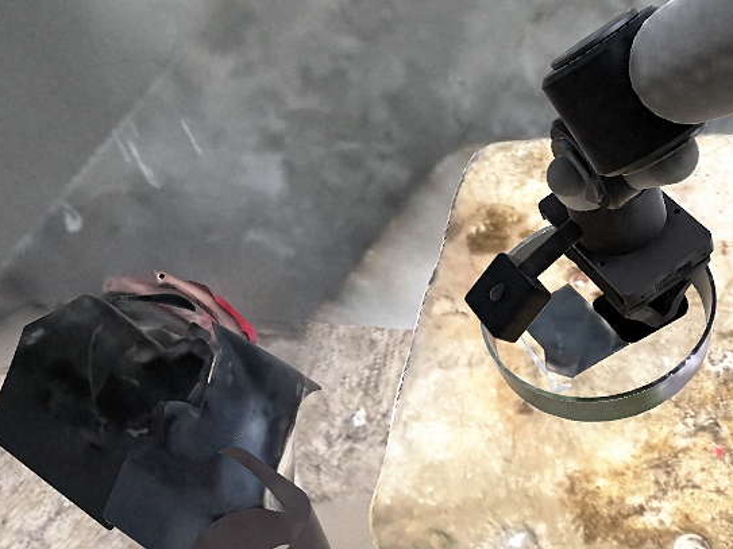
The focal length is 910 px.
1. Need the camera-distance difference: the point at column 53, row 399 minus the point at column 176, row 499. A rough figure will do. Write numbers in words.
fourteen centimetres
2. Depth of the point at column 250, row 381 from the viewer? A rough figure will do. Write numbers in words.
one hundred centimetres
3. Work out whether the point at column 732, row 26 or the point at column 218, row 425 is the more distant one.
the point at column 218, row 425
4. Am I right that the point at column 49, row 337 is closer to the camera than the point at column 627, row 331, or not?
no
